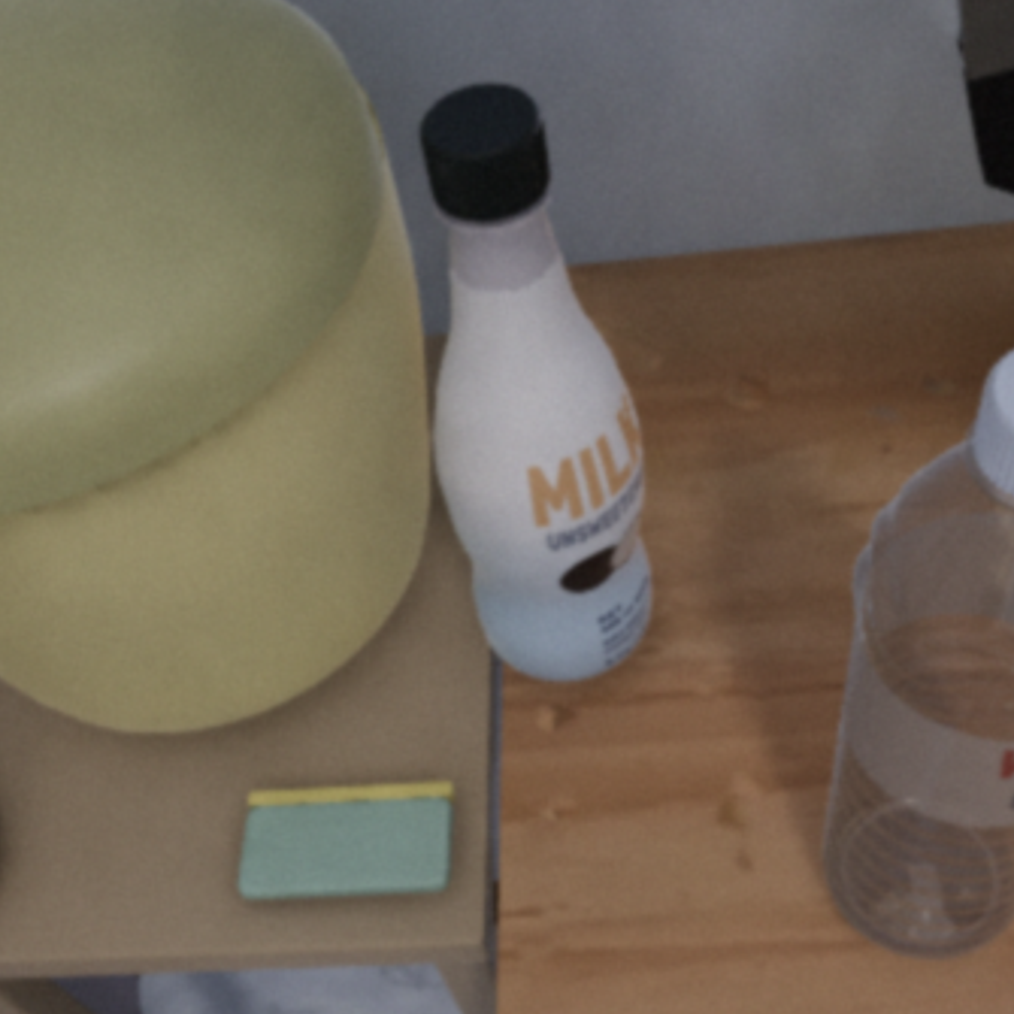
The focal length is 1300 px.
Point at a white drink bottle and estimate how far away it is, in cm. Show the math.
Pixel: (522, 516)
Endpoints: (435, 451), (638, 419)
Apparent size = sqrt((638 - 435)^2 + (451 - 419)^2) = 206 px
True size: about 6.4 cm
Depth = focal length * true size / apparent size = 1300 * 6.4 / 206 = 40.4 cm
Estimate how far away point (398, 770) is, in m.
0.520
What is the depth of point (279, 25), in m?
0.405
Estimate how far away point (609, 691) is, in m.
0.491
